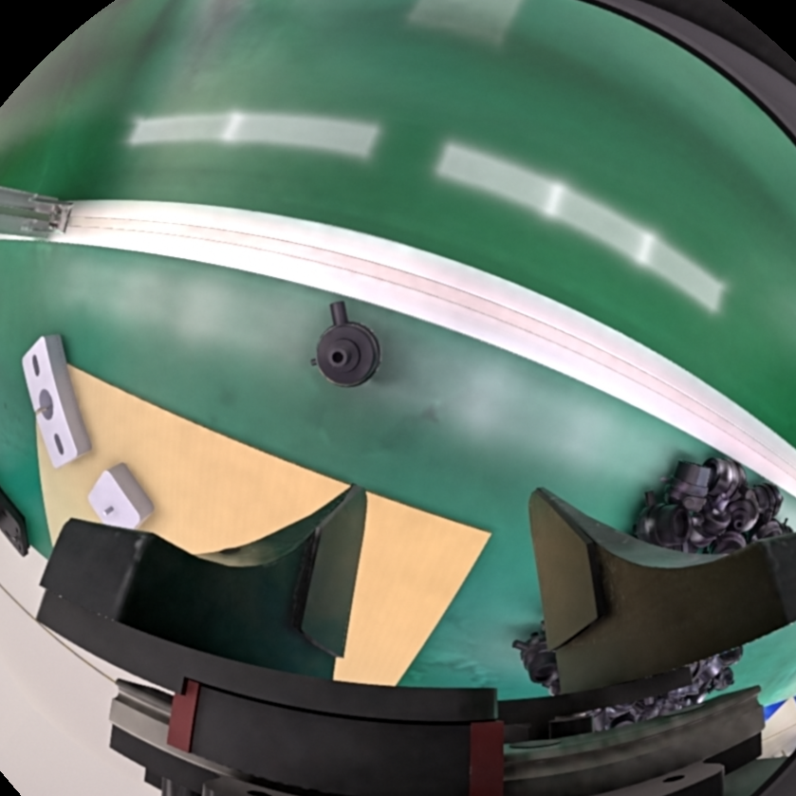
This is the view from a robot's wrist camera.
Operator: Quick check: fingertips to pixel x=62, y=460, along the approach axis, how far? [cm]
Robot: 3.8 centimeters
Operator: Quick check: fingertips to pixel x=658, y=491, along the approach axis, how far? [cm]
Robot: 5.3 centimeters
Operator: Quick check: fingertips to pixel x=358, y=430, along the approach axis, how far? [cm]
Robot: 7.4 centimeters
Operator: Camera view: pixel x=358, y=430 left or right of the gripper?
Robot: left
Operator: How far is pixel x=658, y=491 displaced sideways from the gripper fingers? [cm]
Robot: right 17.0 centimeters
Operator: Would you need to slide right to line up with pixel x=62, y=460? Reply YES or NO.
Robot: NO
